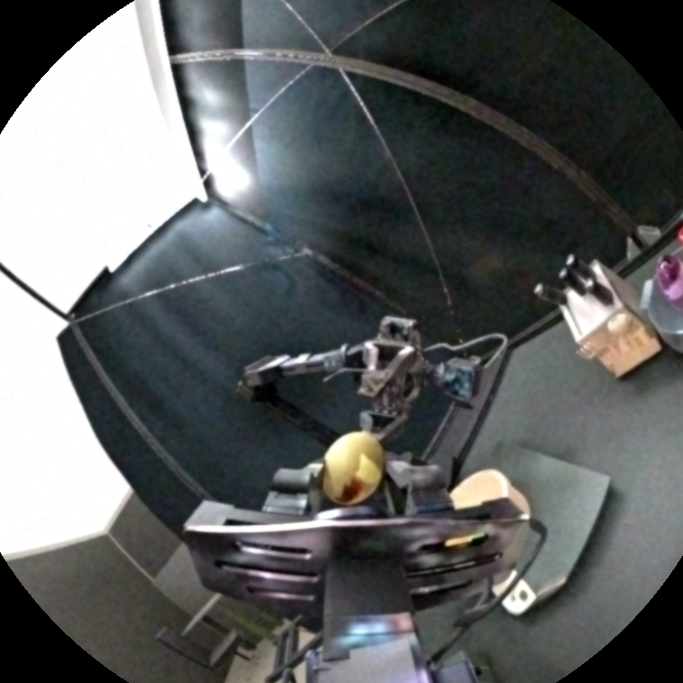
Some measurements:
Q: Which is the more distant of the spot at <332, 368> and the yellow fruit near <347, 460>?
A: Looks like the spot at <332, 368>.
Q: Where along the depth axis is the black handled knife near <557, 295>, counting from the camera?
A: About 23.2 centimeters from the camera.
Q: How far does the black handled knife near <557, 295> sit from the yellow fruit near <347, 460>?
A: Approximately 26.9 centimeters.
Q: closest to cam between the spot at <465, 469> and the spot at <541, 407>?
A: Should be the spot at <541, 407>.
